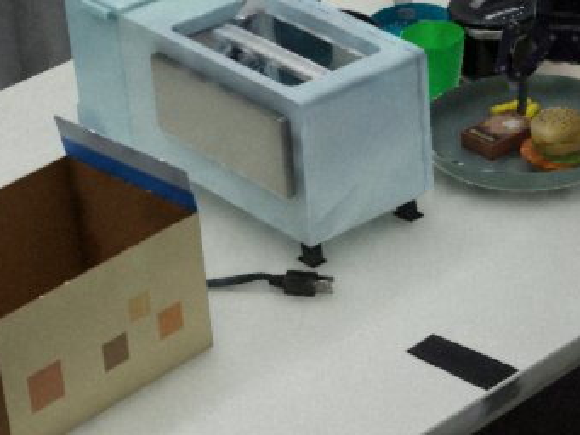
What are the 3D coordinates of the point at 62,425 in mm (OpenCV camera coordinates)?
(-219, 201, 2164)

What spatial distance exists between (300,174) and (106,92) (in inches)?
14.42

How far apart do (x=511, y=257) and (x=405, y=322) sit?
16.3 centimetres

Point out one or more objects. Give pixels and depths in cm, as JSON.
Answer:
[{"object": "cardboard box", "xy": [50, 344], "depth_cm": 211.7}]

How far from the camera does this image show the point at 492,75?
107.21 inches

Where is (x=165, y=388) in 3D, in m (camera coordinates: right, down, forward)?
(-0.123, 0.169, 2.228)

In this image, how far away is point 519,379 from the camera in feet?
7.255

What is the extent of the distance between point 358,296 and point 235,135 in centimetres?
21.7

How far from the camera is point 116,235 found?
2327 millimetres

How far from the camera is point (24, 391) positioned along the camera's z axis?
2113 millimetres

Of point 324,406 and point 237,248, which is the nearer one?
point 324,406

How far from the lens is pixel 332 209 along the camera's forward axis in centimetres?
238.1

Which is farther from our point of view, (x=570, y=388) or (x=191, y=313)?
(x=570, y=388)

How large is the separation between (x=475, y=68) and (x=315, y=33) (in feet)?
1.026

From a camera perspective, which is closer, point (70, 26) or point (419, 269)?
point (419, 269)

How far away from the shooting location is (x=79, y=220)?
2367mm

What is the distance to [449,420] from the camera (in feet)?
7.072

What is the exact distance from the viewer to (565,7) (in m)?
2.485
